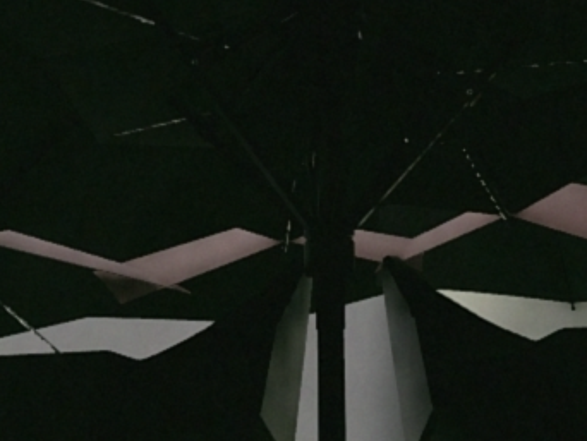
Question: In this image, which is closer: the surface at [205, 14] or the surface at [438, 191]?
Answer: the surface at [205, 14]

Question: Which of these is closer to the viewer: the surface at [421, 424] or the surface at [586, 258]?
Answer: The surface at [421, 424] is closest.

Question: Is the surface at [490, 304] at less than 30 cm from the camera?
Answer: No.

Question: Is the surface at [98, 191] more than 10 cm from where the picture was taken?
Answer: Yes.

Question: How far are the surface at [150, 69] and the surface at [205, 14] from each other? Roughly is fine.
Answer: Just about 3 cm.

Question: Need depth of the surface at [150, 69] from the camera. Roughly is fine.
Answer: 15 cm.

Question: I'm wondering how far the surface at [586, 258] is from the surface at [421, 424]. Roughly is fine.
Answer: About 34 cm.

